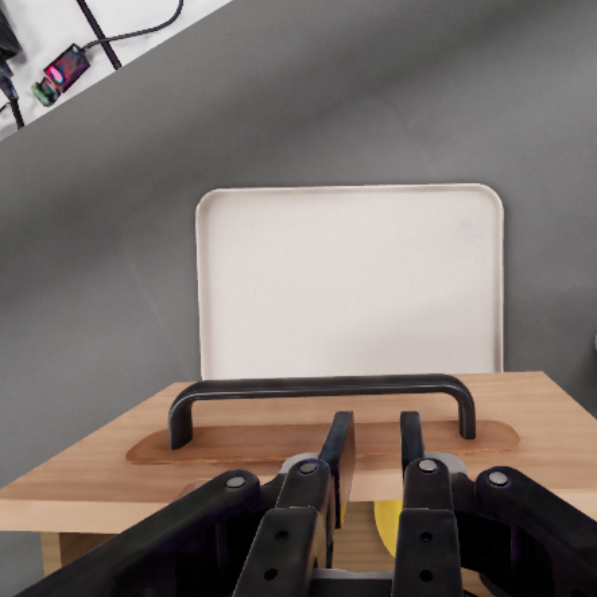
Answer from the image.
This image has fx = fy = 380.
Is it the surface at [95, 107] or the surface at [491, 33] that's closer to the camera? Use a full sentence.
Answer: Of the surface at [95, 107] and the surface at [491, 33], the lower depth value goes to the surface at [491, 33].
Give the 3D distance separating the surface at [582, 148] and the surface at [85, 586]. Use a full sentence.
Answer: The direct distance between the surface at [582, 148] and the surface at [85, 586] works out to 0.535 metres.
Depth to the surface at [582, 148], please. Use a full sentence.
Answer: In this image, the depth of the surface at [582, 148] is roughly 0.378 metres.
